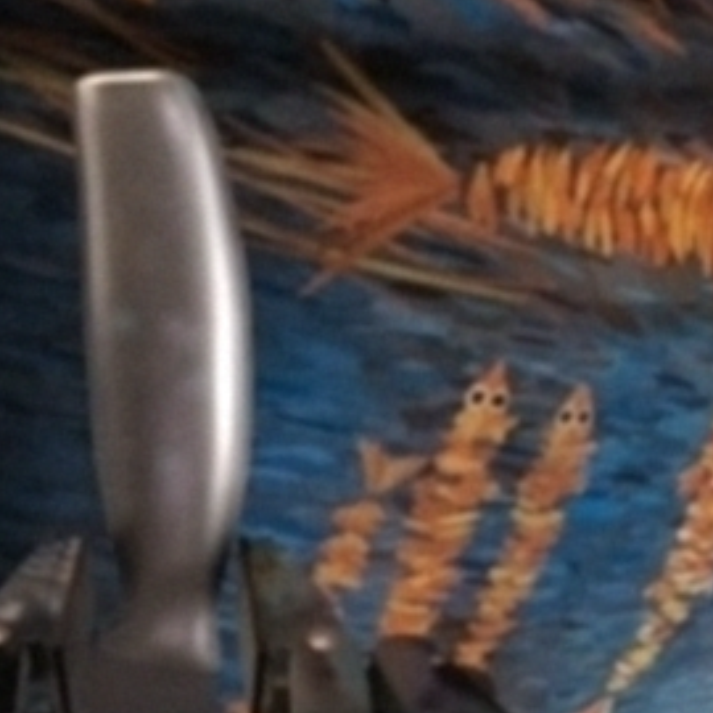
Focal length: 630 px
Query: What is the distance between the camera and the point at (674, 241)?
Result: Depth: 205mm.
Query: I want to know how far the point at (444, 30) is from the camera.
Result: Close to 142mm.
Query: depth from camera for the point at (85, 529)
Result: It's about 176mm away.
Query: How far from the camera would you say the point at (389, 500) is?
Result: The depth is 200mm.
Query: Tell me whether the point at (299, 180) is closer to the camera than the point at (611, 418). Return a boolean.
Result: true
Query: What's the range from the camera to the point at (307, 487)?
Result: About 191mm from the camera.
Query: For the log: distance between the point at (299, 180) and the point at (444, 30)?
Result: Around 55mm, point to point.
